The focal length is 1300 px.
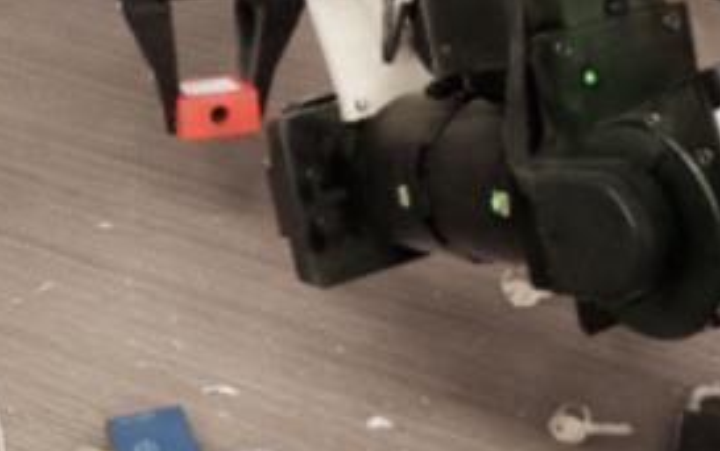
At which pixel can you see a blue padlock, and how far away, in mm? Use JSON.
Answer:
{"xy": [154, 433], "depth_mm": 570}

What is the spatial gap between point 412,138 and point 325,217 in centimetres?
5.1

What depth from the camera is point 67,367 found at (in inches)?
24.21

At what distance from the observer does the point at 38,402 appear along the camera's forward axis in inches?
23.47

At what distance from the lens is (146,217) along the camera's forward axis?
27.88 inches

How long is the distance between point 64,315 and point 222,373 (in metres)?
0.09

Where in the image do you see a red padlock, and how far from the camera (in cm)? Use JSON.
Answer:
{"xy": [225, 104], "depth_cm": 60.9}

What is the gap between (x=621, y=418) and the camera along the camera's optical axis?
0.63 meters

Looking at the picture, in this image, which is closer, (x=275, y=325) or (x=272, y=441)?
(x=272, y=441)

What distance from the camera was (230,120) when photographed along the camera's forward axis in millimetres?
612

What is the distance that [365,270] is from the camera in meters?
0.48

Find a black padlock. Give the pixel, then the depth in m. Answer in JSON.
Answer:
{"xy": [710, 439], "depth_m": 0.612}

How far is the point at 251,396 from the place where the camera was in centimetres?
61.5

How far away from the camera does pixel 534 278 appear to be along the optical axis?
0.37 meters

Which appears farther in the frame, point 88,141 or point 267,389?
point 88,141

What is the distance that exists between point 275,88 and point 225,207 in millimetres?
125

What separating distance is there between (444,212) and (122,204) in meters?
0.33

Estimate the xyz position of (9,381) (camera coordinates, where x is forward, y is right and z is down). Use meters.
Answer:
(0.604, -0.166, 0.074)

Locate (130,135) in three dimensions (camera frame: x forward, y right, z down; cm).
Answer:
(76.4, -13.6, -5.3)

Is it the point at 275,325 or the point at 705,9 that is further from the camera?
the point at 705,9
